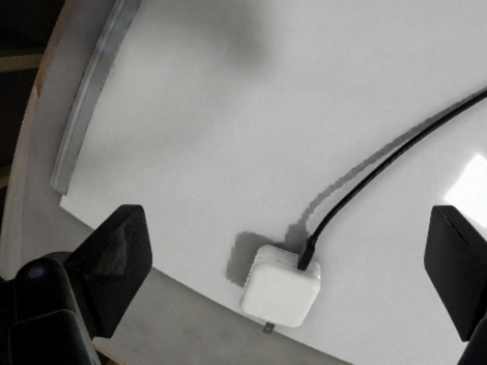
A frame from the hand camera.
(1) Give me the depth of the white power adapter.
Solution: 22.0 centimeters
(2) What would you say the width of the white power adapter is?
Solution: 4.5 centimeters
